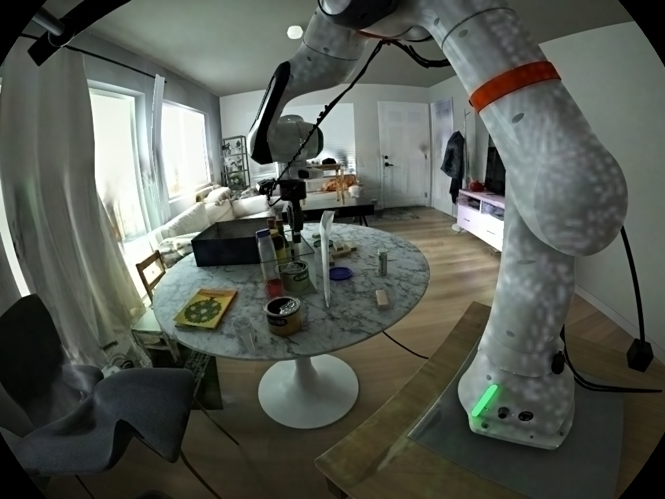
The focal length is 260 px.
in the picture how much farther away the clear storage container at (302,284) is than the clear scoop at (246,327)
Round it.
20 centimetres
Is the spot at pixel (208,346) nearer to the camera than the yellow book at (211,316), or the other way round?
the spot at pixel (208,346)
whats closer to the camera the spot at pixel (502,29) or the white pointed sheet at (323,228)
the spot at pixel (502,29)
